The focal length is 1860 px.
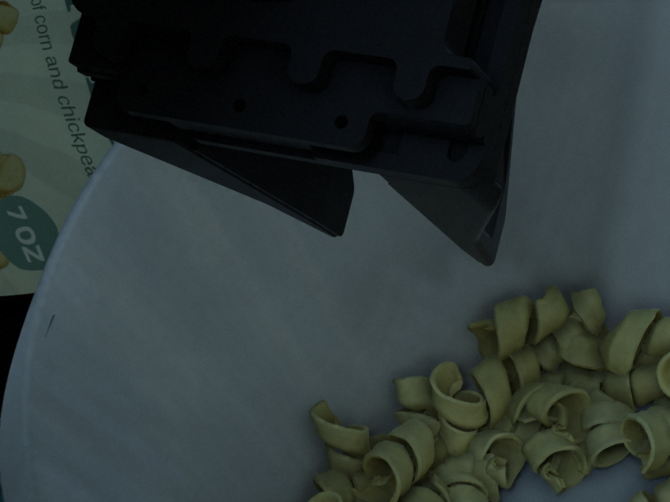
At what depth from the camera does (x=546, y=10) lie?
0.587 metres

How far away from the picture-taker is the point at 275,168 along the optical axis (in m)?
0.387

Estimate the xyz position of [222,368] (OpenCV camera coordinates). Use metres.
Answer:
(-0.035, 0.036, 0.575)

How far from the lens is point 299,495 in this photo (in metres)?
0.594

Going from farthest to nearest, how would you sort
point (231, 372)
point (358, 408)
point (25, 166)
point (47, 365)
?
1. point (25, 166)
2. point (358, 408)
3. point (231, 372)
4. point (47, 365)

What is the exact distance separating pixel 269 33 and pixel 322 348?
0.963 ft

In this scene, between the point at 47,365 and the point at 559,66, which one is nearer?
the point at 47,365

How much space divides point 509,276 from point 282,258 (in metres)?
0.085

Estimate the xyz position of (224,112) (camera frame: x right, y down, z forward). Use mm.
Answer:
(-20, -25, 329)

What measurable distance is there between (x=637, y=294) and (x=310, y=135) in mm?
326

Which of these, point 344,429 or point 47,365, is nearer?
point 47,365

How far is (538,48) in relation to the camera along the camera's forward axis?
1.949ft

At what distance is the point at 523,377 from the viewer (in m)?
0.620

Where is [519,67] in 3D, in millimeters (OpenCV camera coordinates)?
(33, -33, 331)

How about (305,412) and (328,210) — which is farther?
(305,412)

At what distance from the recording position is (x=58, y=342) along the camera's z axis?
0.512 meters

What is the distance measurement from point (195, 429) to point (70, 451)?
0.222ft

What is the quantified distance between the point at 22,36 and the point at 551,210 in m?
0.226

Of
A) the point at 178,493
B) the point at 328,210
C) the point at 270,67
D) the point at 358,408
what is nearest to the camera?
the point at 270,67

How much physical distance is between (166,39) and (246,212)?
0.803ft

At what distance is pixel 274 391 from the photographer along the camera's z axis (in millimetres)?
593

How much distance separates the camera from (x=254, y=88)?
12.89 inches

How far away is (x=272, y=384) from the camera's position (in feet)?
1.944
